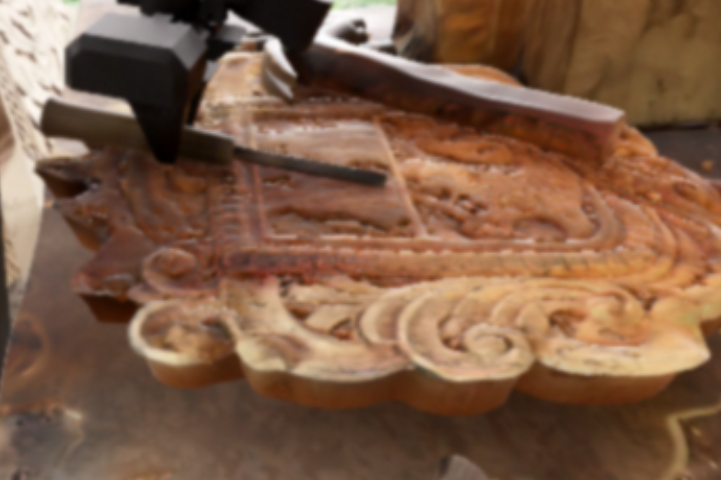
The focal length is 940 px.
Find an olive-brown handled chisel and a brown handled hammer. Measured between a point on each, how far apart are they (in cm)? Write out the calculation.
Olive-brown handled chisel: pixel (201, 151), depth ≈ 54.6 cm
Brown handled hammer: pixel (508, 117), depth ≈ 60.0 cm
Offset across the image ≈ 19.3 cm
Depth offset = 60.0 - 54.6 = 5.4 cm
Distance = sqrt(offset across the image^2 + depth offset^2) = sqrt(19.3^2 + 5.4^2) = 20.0 cm
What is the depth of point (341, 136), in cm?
59.5
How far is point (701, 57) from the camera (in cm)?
76.9
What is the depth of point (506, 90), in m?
0.617
